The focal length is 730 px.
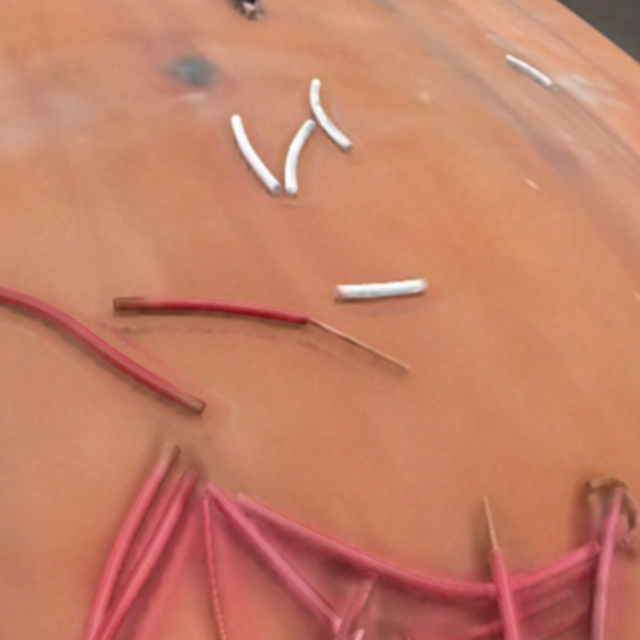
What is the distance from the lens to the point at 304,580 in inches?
4.22

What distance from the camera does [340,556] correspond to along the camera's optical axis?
11.3 centimetres

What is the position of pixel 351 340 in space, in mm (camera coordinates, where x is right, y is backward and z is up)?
(6, -146, -4)

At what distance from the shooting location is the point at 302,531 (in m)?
0.113

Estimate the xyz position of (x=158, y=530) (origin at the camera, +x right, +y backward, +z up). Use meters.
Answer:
(-0.023, -0.104, -0.032)

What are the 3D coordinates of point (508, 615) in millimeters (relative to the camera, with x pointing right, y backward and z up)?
(33, -111, -47)

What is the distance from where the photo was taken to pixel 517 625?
109mm

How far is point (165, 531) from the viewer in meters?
0.104

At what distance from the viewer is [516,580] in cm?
11.9

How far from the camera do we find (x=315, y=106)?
0.206 metres

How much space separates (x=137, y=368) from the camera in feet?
0.405

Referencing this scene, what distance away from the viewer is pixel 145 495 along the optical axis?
10.8 cm
